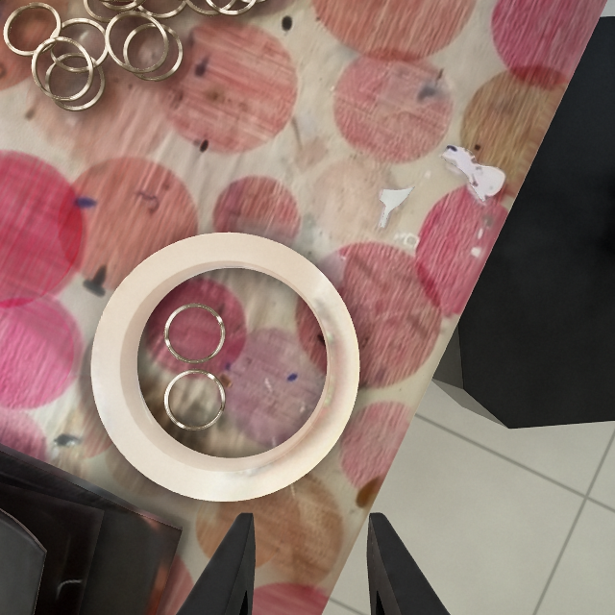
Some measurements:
**Is distance camera to the white scrap at (483, 184) smaller than 4 inches? Write 1 for yes and 0 for no.**
0

**depth of the key ring at (93, 103)**
approximately 7.9 inches

**From the camera, how far is the spot at pixel (206, 265)?**
approximately 7.4 inches

**ok so the masking tape roll at (308, 282) and the spot at pixel (570, 196), which one is further away from the camera in this shot**
the spot at pixel (570, 196)

